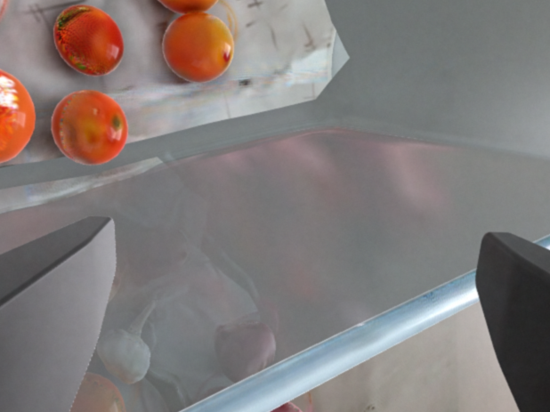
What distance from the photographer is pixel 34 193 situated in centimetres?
37.7

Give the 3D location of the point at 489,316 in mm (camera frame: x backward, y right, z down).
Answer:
(-107, 35, 18)

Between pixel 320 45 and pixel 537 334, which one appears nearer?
pixel 537 334

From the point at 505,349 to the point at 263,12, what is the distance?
439 mm

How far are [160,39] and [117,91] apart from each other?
0.05 meters

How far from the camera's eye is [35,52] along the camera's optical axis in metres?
0.40

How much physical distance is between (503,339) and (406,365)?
0.51 metres

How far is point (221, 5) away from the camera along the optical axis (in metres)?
0.48

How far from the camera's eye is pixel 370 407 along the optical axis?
56.2 centimetres

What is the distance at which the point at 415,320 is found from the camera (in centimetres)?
21.8

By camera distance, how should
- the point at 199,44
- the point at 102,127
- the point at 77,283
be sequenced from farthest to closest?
1. the point at 199,44
2. the point at 102,127
3. the point at 77,283

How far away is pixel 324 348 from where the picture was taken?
194 mm

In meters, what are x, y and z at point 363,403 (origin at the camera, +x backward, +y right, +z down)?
(-0.557, 0.074, 0.165)

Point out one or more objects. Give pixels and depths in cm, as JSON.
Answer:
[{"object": "orange tomato", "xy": [96, 136], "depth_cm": 37.6}]

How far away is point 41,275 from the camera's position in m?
0.08

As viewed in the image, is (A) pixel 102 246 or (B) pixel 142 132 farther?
(B) pixel 142 132

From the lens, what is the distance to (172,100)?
0.45 m
